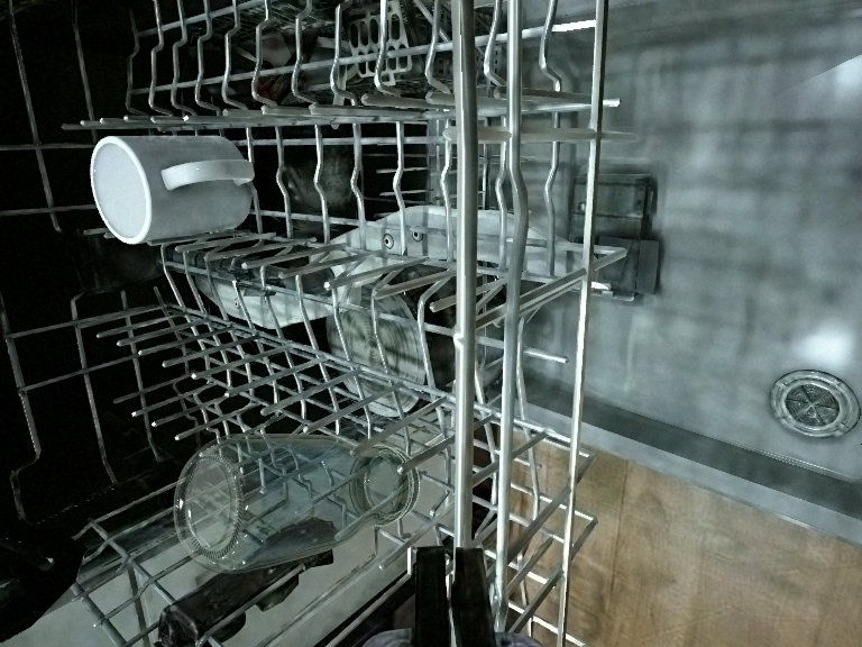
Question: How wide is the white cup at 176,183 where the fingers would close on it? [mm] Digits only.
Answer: 80

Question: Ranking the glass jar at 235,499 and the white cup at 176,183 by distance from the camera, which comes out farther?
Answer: white cup

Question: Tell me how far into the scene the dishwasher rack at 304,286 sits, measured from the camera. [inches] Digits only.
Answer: 17.8

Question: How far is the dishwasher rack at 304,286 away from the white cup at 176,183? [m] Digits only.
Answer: 0.120

